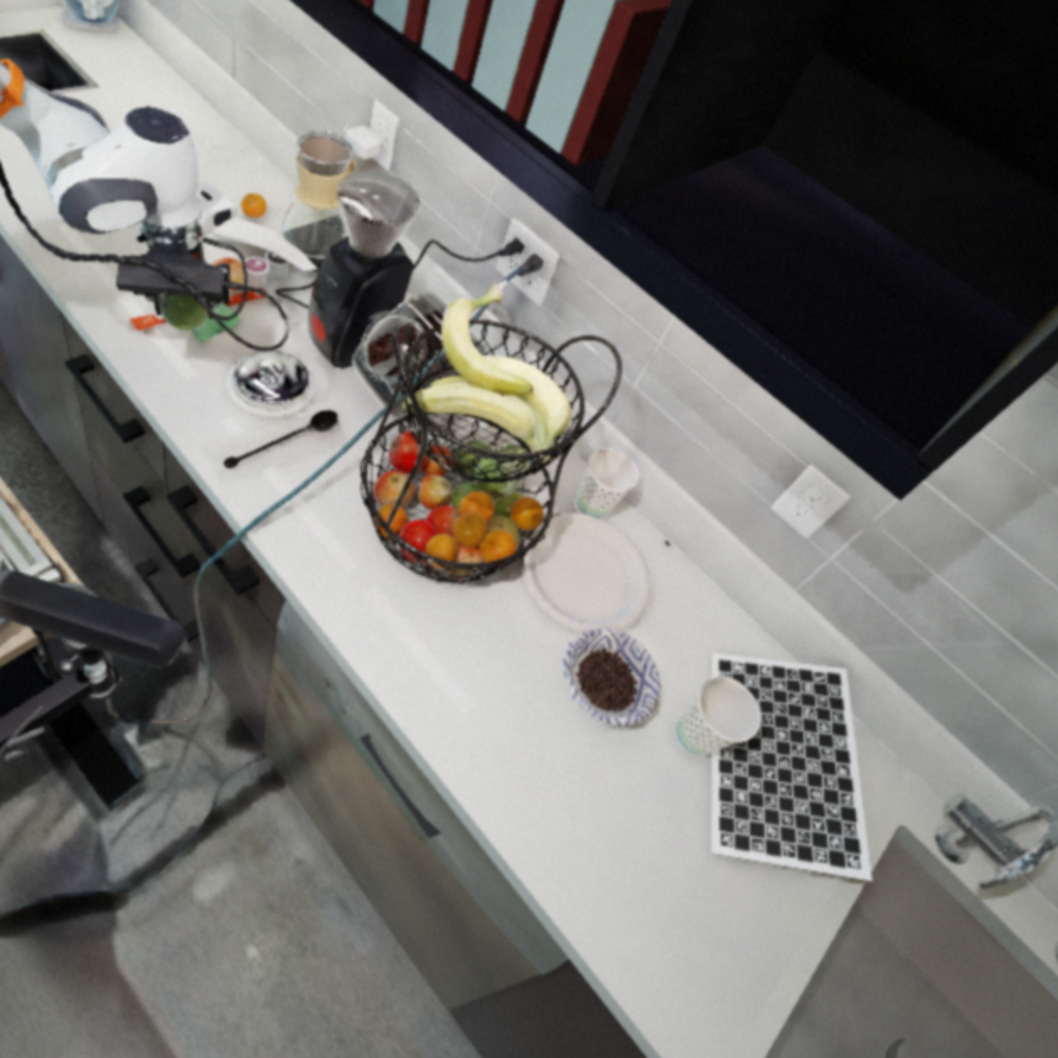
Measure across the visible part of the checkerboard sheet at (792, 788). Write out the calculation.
True span: about 29.7 cm
Endpoints: (791, 867), (794, 662)
Span in the image = sqrt((794 - 791)^2 + (867 - 662)^2) = 205 px
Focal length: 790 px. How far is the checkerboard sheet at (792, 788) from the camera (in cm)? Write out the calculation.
Distance from the camera = focal length * true span / span in the image = 790 * 29.7 / 205 = 114.5 cm
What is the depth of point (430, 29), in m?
0.916
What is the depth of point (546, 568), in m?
1.303
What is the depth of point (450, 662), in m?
1.160
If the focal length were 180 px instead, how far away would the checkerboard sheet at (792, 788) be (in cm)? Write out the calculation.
Distance from the camera = focal length * true span / span in the image = 180 * 29.7 / 205 = 26.1 cm
